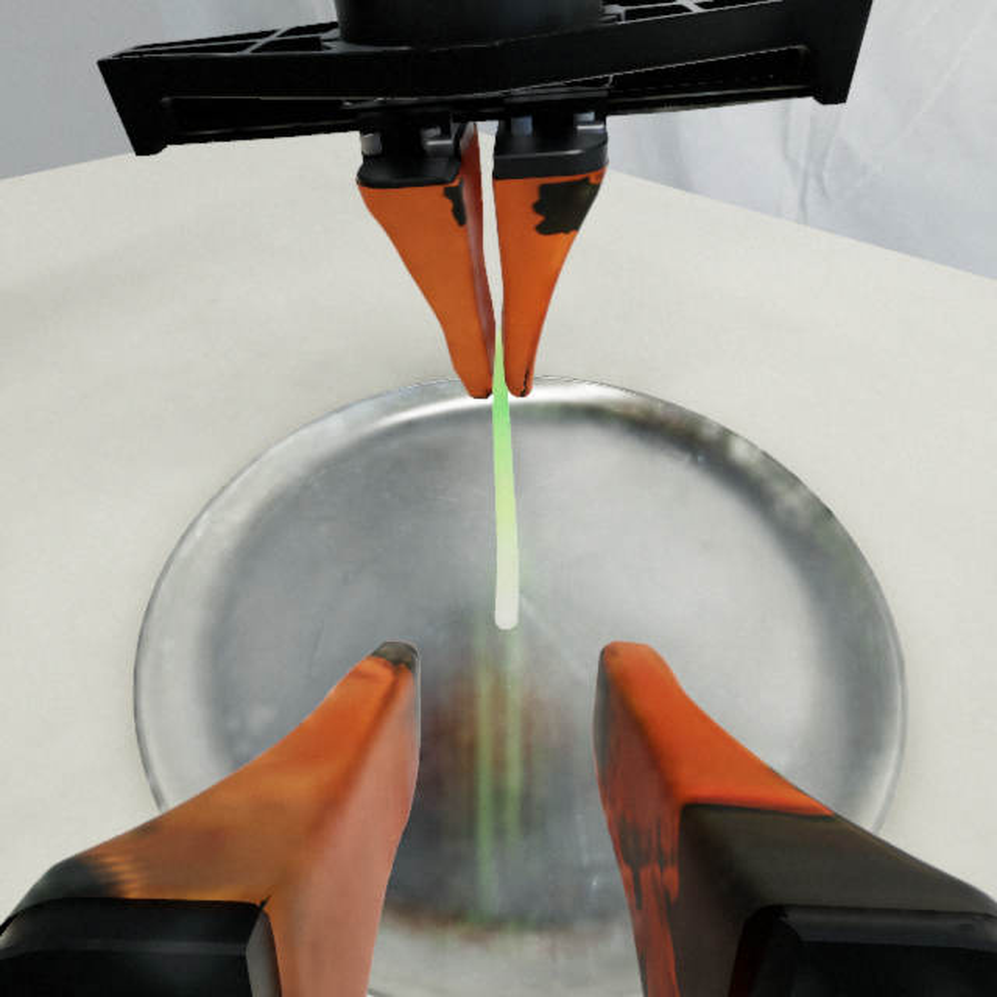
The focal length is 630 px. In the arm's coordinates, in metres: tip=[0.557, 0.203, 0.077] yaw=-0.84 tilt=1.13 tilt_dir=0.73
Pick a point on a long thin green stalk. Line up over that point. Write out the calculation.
Long thin green stalk: at (507, 494)
Spot straight below the gripper: (501, 837)
Gap right in the picture ≈ 0.000 m
Gap up in the picture ≈ 0.050 m
Picture right, in the arm's axes = (cos(yaw), sin(yaw)) = (cos(-0.84), sin(-0.84)) = (0.667, -0.745)
Picture up, in the arm's axes = (-sin(yaw), cos(yaw)) = (0.745, 0.667)
Move = gap right × picture right + gap up × picture up = 0.000 × (0.667, -0.745) + 0.050 × (0.745, 0.667) = (0.037, 0.033) m
New position = tip + move = (0.557, 0.203) + (0.037, 0.033) = (0.594, 0.236) m
Distance to move = √(0.037² + 0.033²) = 0.050 m
Lined up already (within 0.02 m)? 0.050 ≥ 0.02, so no
